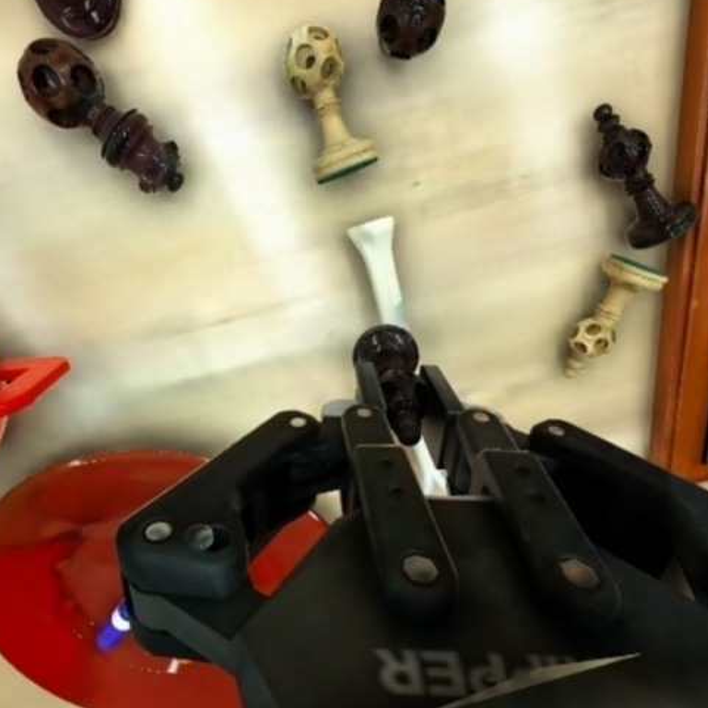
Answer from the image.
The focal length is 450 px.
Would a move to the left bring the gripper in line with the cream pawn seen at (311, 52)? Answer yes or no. Yes.
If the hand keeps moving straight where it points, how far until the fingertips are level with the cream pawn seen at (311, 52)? About 6.8 cm.
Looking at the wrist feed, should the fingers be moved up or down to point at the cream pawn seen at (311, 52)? Up.
